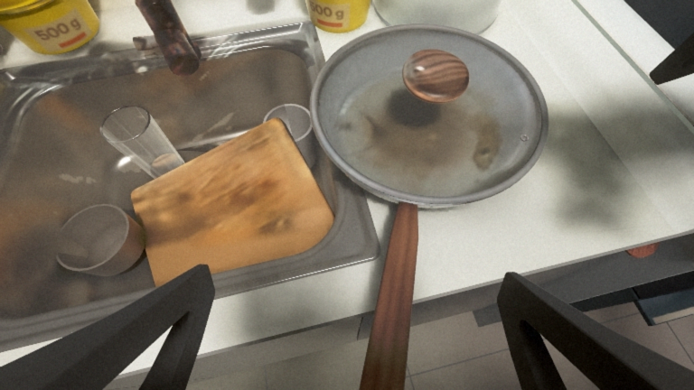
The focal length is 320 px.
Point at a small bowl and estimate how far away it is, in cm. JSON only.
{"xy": [114, 226], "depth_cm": 50.4}
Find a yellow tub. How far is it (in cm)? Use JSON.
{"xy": [77, 24], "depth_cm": 44.9}
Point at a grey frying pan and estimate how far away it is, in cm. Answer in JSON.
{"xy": [394, 298], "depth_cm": 23.9}
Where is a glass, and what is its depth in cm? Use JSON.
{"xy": [150, 140], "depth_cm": 47.0}
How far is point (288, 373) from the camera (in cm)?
103.8
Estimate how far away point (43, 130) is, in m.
0.457
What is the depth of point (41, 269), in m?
0.403
